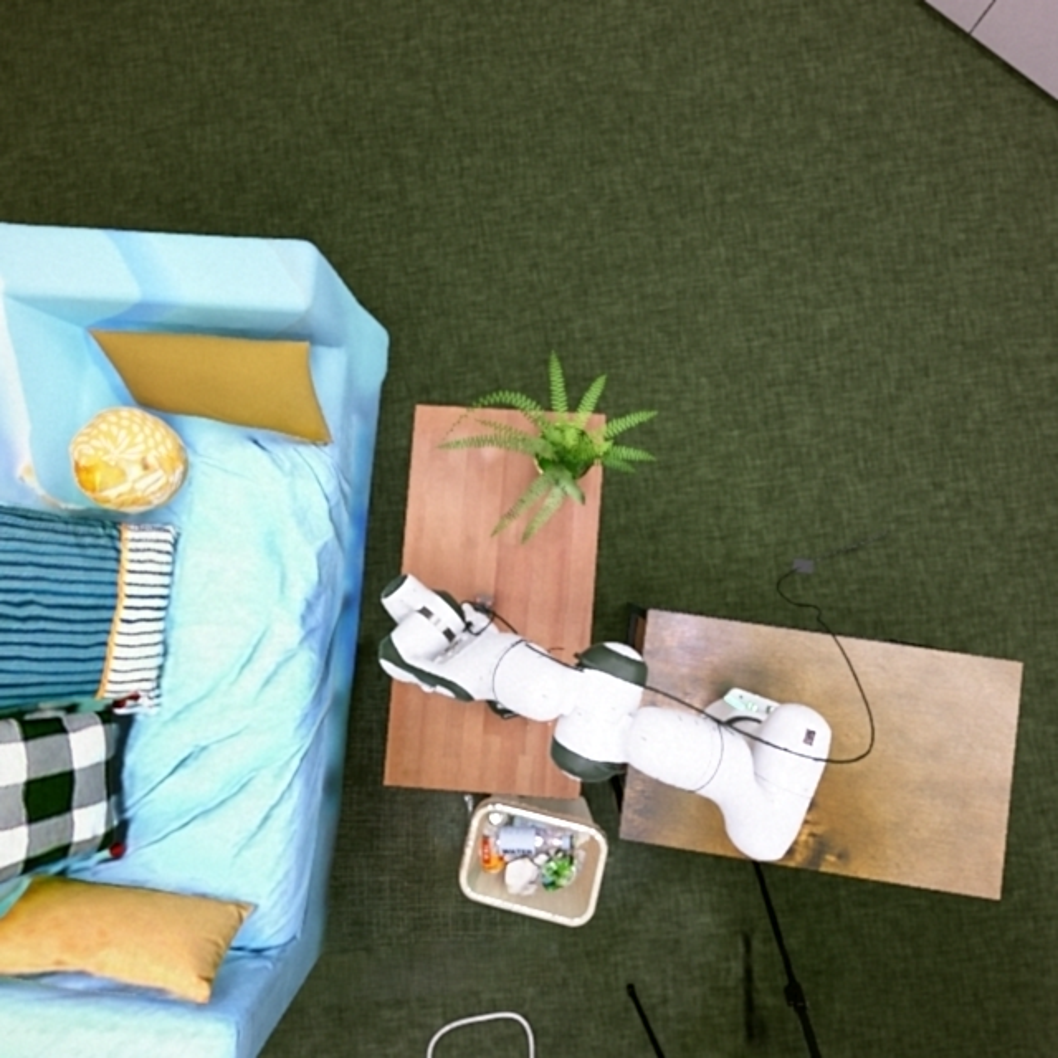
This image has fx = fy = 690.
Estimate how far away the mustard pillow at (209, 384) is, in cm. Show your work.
Physical size ≈ 20.5 cm
Edge pixels: (206, 419), (214, 335)
Size in pixels = √((214 - 206)² + (419 - 335)²) = 84 px
Depth = focal length × physical size / size in pixels = 690 × 20.5 / 84 = 168.4 cm
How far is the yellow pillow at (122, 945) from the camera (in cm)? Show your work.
Physical size ≈ 23.0 cm
Edge pixels: (117, 991), (130, 886)
Size in pixels = √((130 - 117)² + (991 - 886)²) = 106 px
Depth = focal length × physical size / size in pixels = 690 × 23.0 / 106 = 149.7 cm
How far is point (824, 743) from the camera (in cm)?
109.9
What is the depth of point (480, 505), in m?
1.640
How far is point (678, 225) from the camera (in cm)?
213.4
